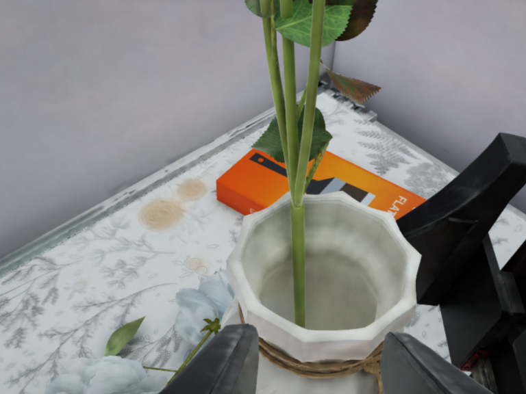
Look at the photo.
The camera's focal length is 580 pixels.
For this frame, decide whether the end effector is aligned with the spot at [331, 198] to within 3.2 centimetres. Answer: No.
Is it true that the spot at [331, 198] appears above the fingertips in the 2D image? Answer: Yes.
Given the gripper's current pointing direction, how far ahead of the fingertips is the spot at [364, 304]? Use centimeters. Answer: 9.7
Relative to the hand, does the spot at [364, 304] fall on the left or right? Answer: right
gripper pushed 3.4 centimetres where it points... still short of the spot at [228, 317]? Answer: Yes.
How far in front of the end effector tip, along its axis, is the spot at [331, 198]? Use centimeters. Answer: 9.9
